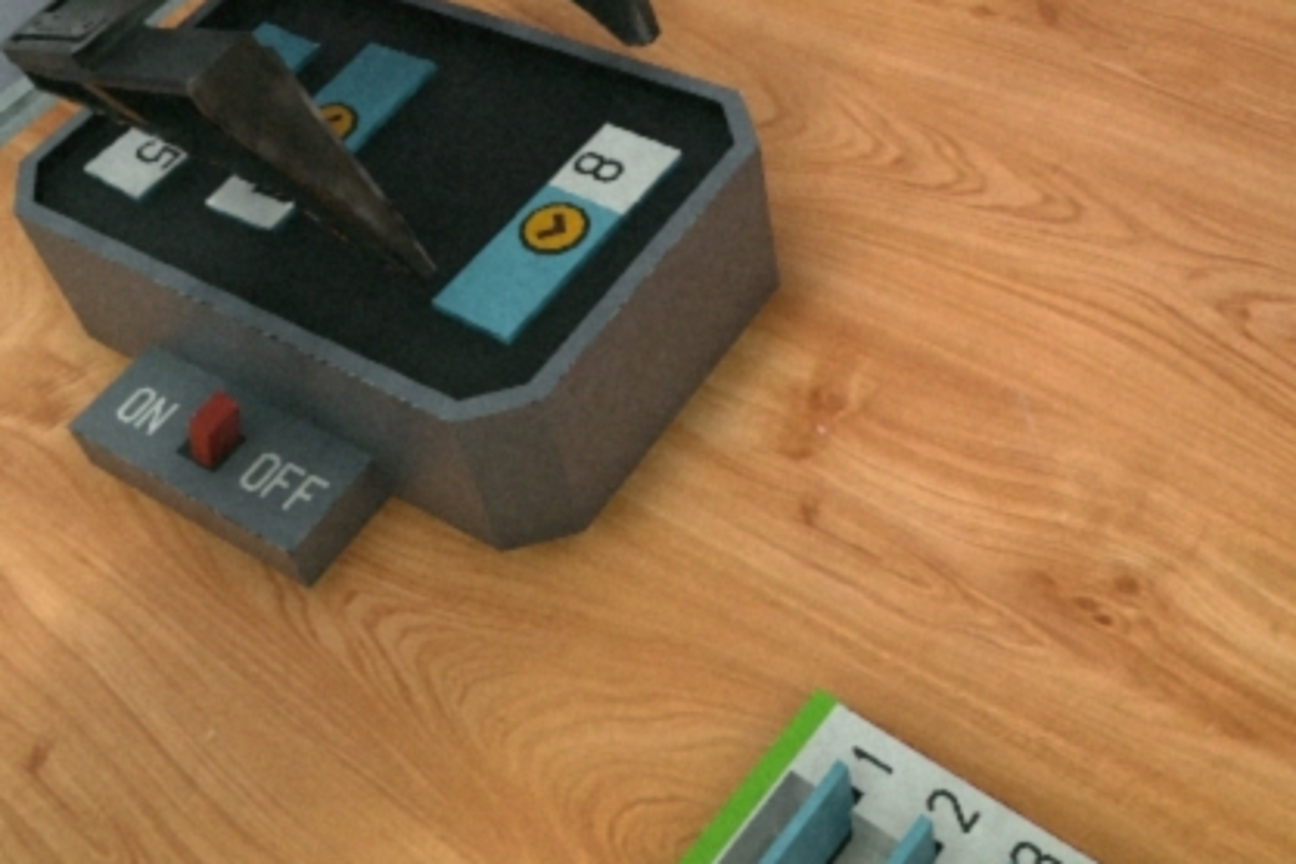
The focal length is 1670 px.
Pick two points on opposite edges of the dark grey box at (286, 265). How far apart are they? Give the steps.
Real size ~ 21.0 cm
Opposite edges: (16, 181), (695, 393)
Size in the image = sqrt((695 - 16)**2 + (393 - 181)**2) = 711 px
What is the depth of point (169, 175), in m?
0.49
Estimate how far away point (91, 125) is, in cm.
51.1
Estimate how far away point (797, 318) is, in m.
0.48
